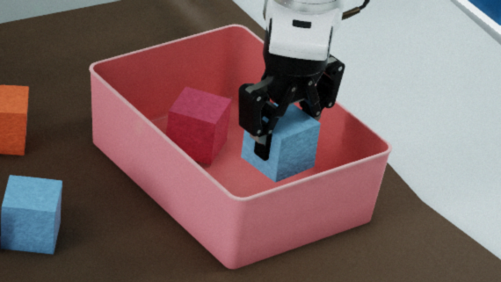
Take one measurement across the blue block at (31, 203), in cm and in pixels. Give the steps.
Actual size: about 8.6 cm
Endpoints: (27, 251), (34, 177)
Size in the image = sqrt((34 - 27)^2 + (251 - 177)^2) = 74 px
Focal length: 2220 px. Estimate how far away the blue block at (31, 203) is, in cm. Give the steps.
Depth = focal length * actual size / size in the image = 2220 * 8.6 / 74 = 258.0 cm
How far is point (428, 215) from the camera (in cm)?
270.1
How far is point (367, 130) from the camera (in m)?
2.649
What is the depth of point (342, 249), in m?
2.623
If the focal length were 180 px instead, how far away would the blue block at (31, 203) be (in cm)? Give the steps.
Depth = focal length * actual size / size in the image = 180 * 8.6 / 74 = 20.9 cm
